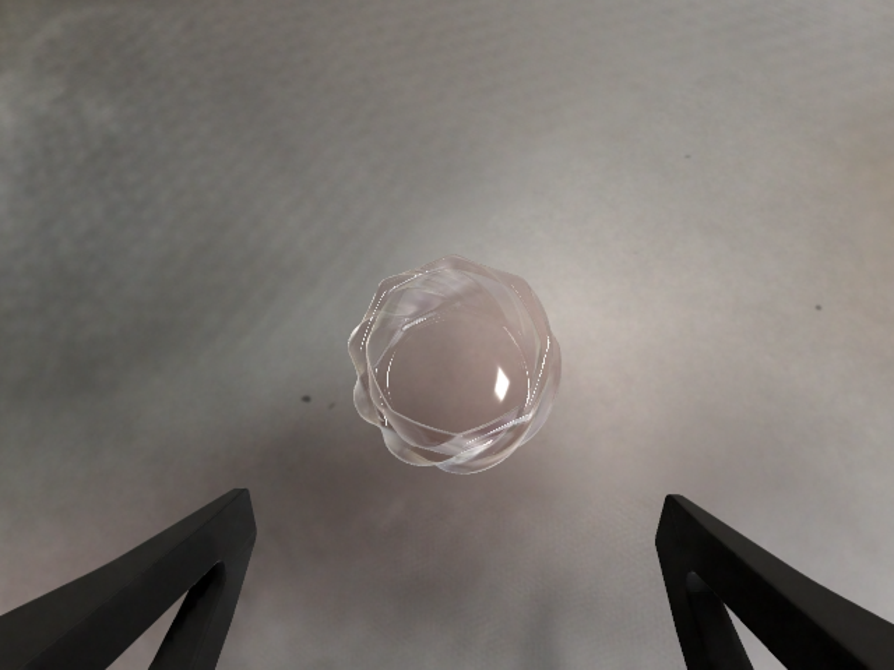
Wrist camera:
What's the remaining forward stroke to the clear pinkish faceted glass seen at (471, 323)? Use a full sentence.
The forward offset of the clear pinkish faceted glass seen at (471, 323) from the gripper's fingertips along the tool axis is 0.100 meters.

Is the gripper to the left of the spot at pixel (333, 425) in the image? True or false?
False

Along the approach direction, how far must the gripper still advance to reach the spot at pixel (333, 425)? Use a full sentence.
Along where the gripper points, the separation between its tips and the spot at pixel (333, 425) is 0.076 meters.

How far left or right of the fingertips is the clear pinkish faceted glass seen at (471, 323)? Use a full sentence.
The lateral offset of the clear pinkish faceted glass seen at (471, 323) from the gripper fingertips is 0.005 meters right.

Which way should the end effector shift to line up with the spot at pixel (210, 419), left or right? Use a full sentence.
The side of the gripper that the spot at pixel (210, 419) is on is the left.

